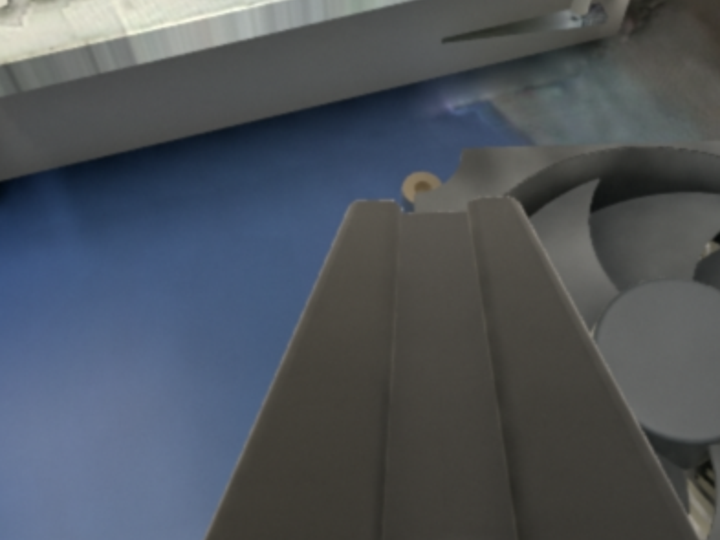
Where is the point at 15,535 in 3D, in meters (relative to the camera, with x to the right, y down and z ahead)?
(-0.062, 0.048, 0.163)

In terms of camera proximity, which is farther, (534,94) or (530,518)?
(534,94)

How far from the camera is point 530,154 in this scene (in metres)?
0.151

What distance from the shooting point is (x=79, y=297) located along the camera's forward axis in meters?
0.187

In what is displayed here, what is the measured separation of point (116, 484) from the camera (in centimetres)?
16.7

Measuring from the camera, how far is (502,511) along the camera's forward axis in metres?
0.034

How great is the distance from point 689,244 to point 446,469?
12.2cm

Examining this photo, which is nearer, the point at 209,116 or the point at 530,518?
the point at 530,518

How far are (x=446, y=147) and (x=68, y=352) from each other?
0.093 m

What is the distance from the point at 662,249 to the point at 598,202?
1.7 centimetres

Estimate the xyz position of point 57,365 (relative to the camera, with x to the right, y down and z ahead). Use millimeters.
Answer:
(-59, 19, 179)

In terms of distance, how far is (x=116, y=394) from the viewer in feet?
0.578

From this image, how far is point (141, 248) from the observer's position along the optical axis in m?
0.193

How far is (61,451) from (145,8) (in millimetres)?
83

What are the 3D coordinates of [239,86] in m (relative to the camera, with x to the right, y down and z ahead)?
(-0.026, -0.039, 0.198)

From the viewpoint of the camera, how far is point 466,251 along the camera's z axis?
0.061 metres

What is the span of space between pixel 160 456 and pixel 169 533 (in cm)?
1.5

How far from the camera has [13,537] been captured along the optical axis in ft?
0.534

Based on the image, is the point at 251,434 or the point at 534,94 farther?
the point at 534,94

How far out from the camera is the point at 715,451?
0.128 metres

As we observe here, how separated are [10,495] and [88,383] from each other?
0.98 inches
